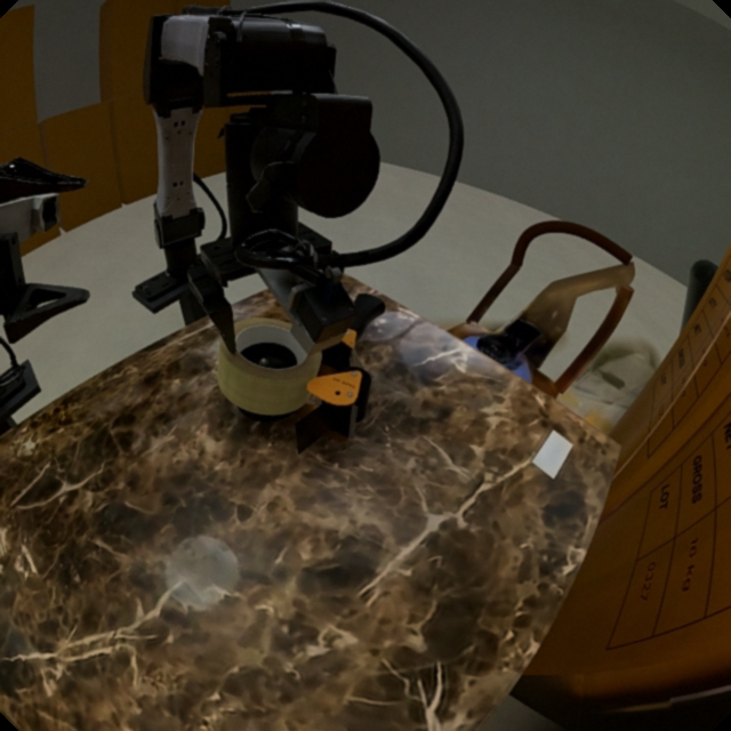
### How far does the camera sit from the white paper label at <559, 446>?
(A) 388 millimeters
(B) 1172 millimeters
(C) 674 millimeters
(D) 223 millimeters
A

### Which is at a greater distance from the camera, the spot at <174, 58> or the brown chair at <559, 310>?
(A) the brown chair at <559, 310>
(B) the spot at <174, 58>
A

### Any idea how far the brown chair at <559, 310> is from the white paper label at <559, 446>?
(A) 1414 millimeters
(B) 806 millimeters
(C) 2478 millimeters
B

### I need to know: is the spot at <19, 337> over 320 millimeters from the camera?
(A) No
(B) Yes
A

### What distance is the spot at <683, 503> from the camera at?
(A) 411 millimeters
(B) 819 millimeters
A

### Distance from the spot at <270, 366> to the spot at <316, 8>?
(A) 161 millimeters
(B) 233 millimeters
(C) 339 millimeters
C

